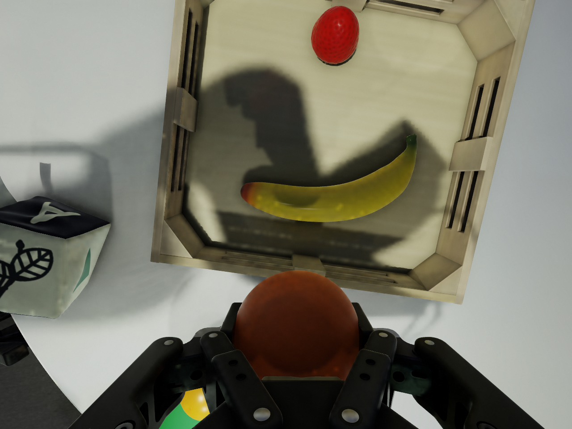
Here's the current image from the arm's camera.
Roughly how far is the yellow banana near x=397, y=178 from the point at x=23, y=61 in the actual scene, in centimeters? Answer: 39 centimeters
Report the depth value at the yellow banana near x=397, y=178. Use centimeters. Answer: 27 centimeters
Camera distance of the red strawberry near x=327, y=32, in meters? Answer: 0.25 meters
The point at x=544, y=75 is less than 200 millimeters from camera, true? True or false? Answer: false
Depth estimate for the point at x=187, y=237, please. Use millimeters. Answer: 279 millimeters
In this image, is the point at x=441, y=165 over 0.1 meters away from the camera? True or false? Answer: true
